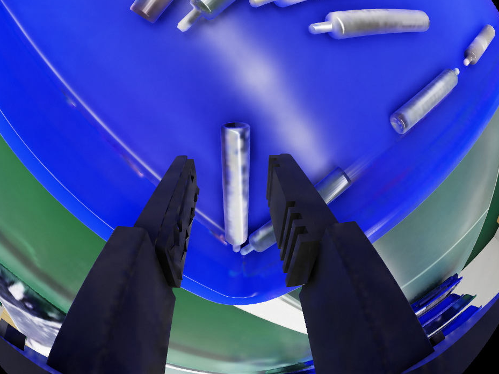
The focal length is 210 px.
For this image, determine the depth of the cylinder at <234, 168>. 76 mm
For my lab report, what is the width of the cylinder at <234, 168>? 11 mm
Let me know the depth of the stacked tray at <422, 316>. 233 mm
